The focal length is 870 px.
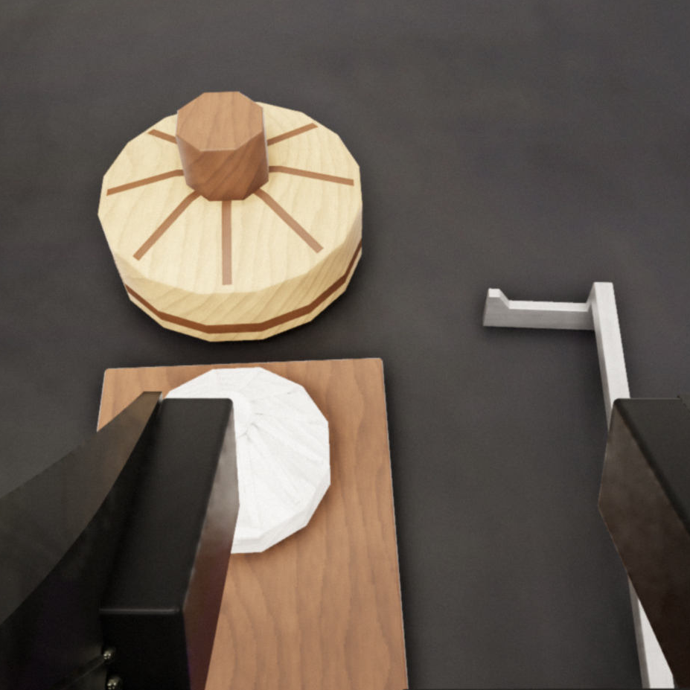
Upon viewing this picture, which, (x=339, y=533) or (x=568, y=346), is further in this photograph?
(x=568, y=346)

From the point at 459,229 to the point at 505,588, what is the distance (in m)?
0.113

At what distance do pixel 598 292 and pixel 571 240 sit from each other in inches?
1.56

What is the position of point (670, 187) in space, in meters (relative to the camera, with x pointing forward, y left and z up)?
(0.277, -0.104, 0.050)

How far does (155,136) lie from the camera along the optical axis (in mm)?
250

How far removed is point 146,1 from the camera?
33.5cm

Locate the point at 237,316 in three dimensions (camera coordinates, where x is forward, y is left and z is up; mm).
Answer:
(229, 29, 7)

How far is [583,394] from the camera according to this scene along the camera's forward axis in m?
0.235

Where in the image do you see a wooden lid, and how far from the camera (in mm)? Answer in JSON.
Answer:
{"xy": [196, 188], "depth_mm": 229}

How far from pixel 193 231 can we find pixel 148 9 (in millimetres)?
150

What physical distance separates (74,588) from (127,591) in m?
0.011

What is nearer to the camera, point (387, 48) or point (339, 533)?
point (339, 533)

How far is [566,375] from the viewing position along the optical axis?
0.238 metres

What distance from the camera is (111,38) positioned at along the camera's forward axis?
12.69 inches

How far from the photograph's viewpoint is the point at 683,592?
9.8 cm

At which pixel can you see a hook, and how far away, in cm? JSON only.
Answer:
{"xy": [605, 327], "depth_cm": 22.4}

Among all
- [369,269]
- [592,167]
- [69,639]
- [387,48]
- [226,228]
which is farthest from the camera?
[387,48]

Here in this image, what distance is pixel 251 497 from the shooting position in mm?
188

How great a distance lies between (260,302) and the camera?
22.5cm
